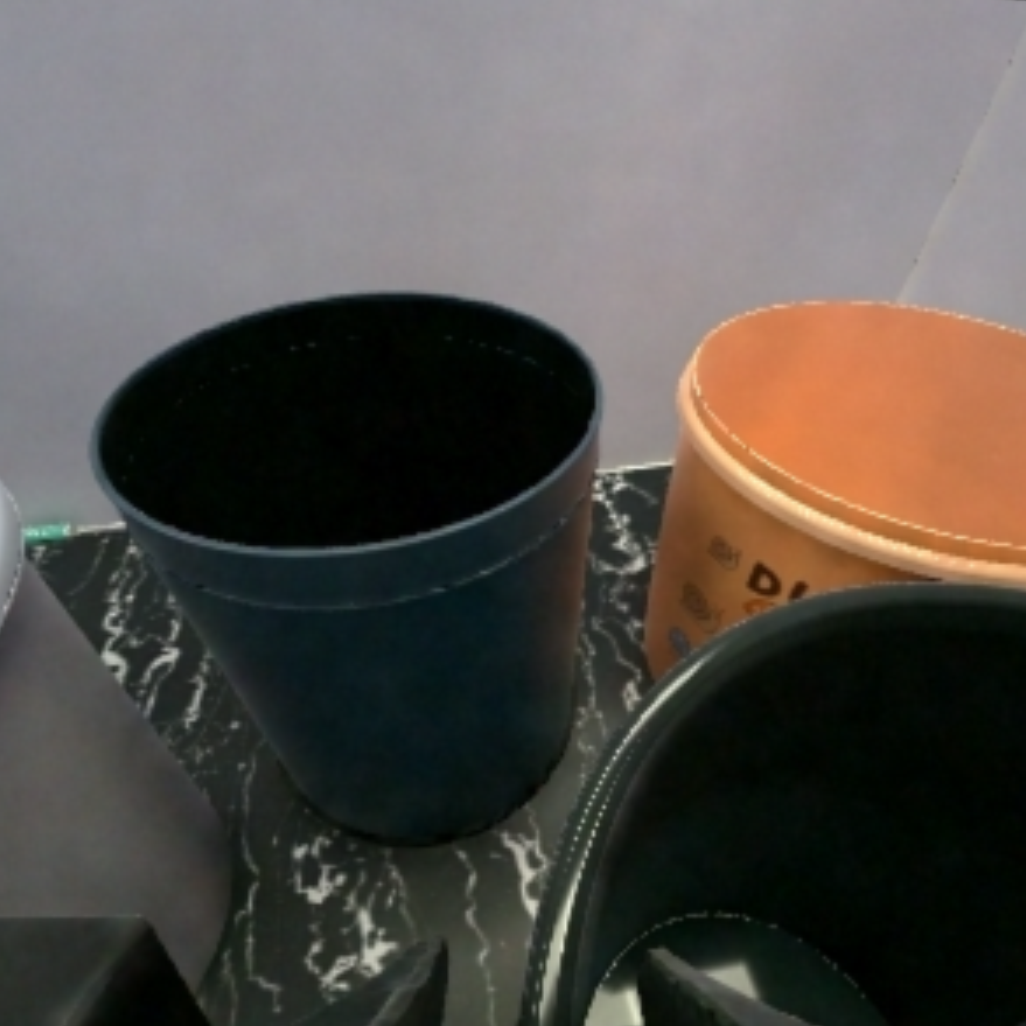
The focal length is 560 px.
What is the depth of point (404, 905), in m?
0.35
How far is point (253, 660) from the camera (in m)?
0.24
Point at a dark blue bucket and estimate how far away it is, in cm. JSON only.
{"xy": [320, 572], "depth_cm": 18.8}
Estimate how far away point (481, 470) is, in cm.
41.3
